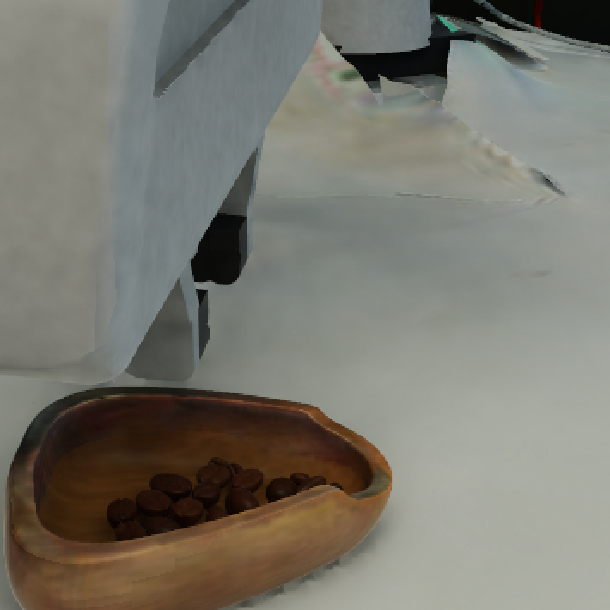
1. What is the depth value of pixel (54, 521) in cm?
About 25.3 cm.
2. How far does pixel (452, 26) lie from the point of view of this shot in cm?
About 70.3 cm.
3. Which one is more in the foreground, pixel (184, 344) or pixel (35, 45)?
Pixel (35, 45).
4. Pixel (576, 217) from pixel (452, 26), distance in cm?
About 27.7 cm.
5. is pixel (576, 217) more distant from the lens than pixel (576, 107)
No.
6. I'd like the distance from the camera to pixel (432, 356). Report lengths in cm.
About 34.8 cm.
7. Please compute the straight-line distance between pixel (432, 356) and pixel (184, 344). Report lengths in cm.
About 14.1 cm.
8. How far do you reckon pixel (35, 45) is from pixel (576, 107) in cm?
About 61.1 cm.
